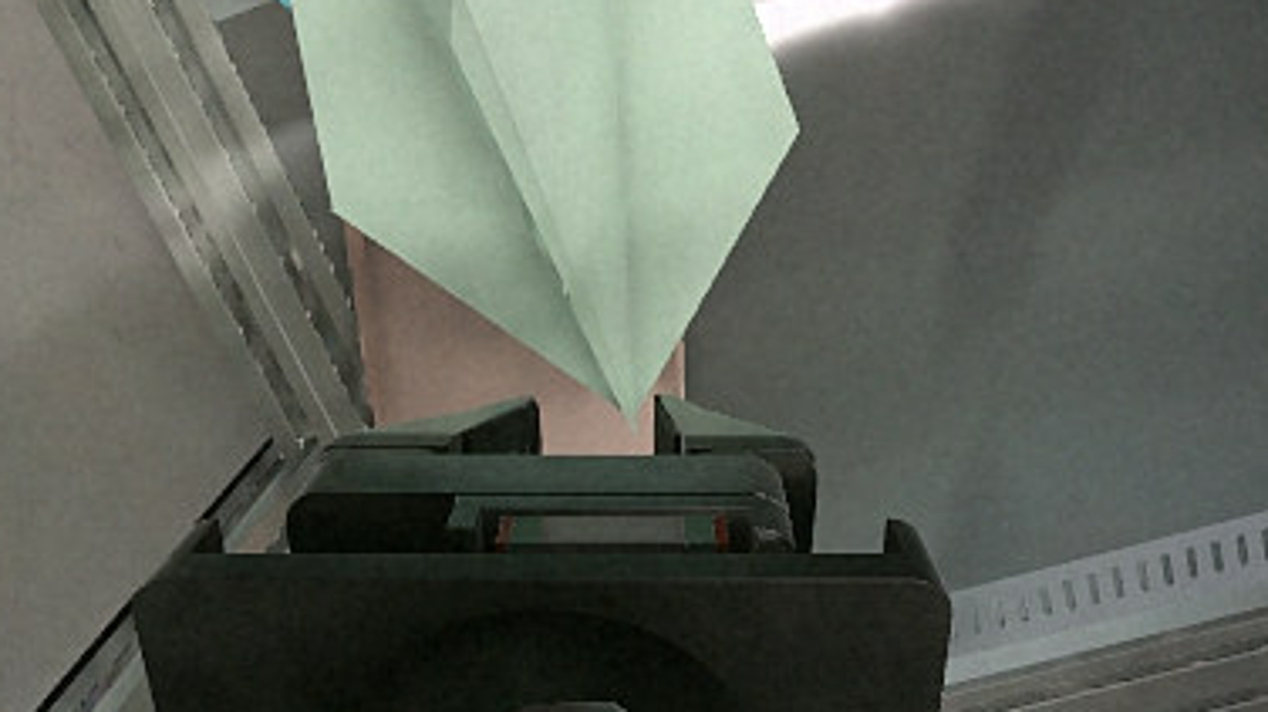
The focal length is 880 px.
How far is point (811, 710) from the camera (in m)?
0.114
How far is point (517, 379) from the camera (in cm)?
36.5
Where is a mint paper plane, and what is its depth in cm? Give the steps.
Location: (591, 62)
Endpoints: (324, 164), (778, 68)
Size in the image = √((778 − 324)² + (164 − 68)²) = 464 px
Actual size ≈ 13.2 cm
Depth = focal length × actual size / size in the image = 880 × 13.2 / 464 = 25.0 cm
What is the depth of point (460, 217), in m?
0.267
